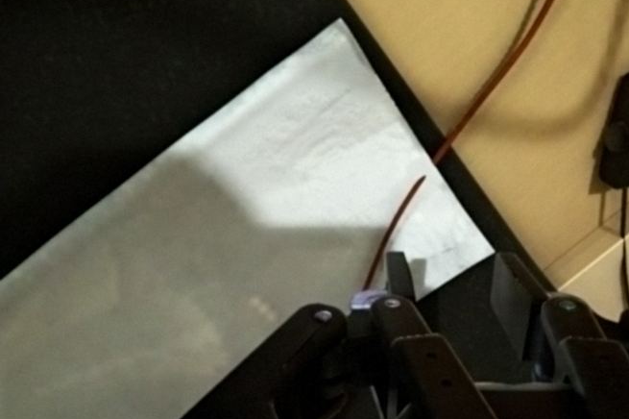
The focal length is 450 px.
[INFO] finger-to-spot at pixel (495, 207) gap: 3.4 in.
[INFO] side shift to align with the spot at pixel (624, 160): Right 4.0 in.
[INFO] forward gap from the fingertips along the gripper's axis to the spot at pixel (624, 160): 2.8 in.
